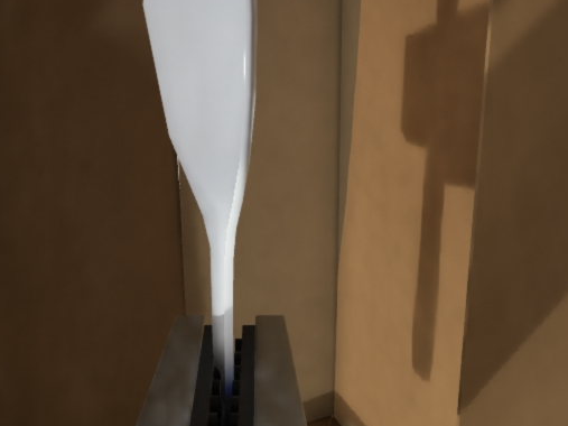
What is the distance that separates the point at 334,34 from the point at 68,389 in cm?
11.5

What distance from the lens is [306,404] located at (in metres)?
0.240

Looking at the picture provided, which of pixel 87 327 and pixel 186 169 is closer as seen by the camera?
pixel 186 169

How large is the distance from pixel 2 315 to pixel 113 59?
0.065 metres

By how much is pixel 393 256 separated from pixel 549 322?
83 mm

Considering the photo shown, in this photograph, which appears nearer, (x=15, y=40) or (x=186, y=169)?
(x=186, y=169)

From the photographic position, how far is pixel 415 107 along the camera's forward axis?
177mm

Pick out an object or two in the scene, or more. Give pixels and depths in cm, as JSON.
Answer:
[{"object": "white utensil", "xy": [205, 84], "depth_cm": 8.3}]

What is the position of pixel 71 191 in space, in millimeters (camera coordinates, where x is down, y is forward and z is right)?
(-5, 183, -51)

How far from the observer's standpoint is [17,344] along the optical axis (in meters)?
0.181

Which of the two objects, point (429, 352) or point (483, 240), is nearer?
point (483, 240)

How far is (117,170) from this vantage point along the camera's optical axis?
19.2cm

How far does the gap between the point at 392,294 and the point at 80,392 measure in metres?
0.084

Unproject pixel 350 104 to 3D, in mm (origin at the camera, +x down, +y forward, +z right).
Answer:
(-29, 207, 18)

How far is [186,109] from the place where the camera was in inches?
3.46

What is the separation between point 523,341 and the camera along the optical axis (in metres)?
0.111

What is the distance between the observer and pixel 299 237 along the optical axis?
221mm

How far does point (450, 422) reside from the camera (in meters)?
0.180
